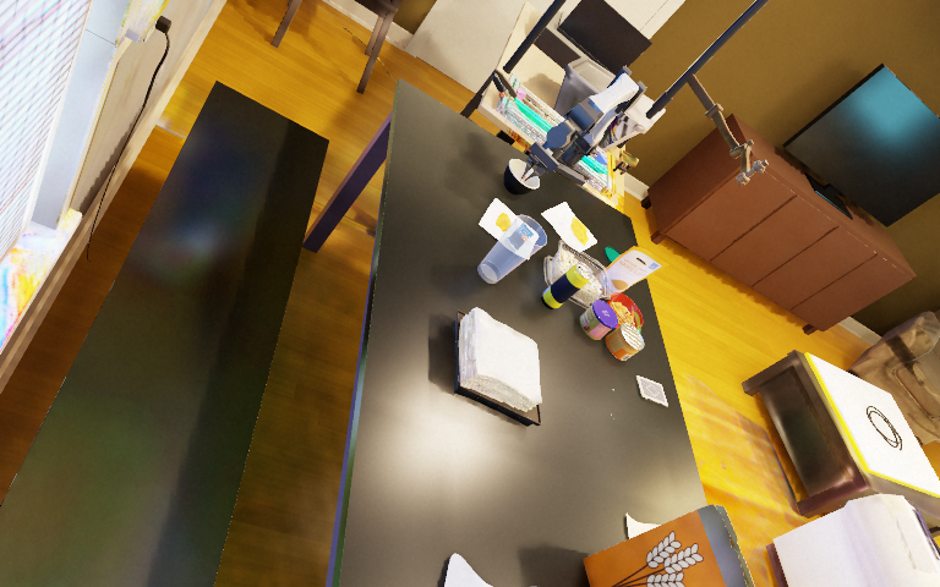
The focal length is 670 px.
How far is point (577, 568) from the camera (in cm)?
128.4
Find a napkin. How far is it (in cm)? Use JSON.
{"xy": [517, 356], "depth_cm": 140.4}
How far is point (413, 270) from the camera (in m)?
1.509
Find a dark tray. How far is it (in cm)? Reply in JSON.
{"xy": [514, 412], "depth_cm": 137.9}
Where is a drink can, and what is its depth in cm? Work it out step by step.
Position in the image: (566, 281)
Edges: (544, 304), (588, 267)
Size in pixels = sqrt((588 - 544)**2 + (304 - 267)**2) = 57 px
Real size ~ 14.9 cm
Depth = focal length * real size / size in pixels = 670 * 14.9 / 57 = 175.1 cm
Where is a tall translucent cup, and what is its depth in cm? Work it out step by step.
Position in the image: (515, 242)
Edges: (482, 278), (538, 223)
Size in pixels = sqrt((538 - 482)**2 + (278 - 223)**2) = 78 px
Real size ~ 19.1 cm
Depth = focal length * real size / size in pixels = 670 * 19.1 / 78 = 164.1 cm
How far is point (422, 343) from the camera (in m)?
1.393
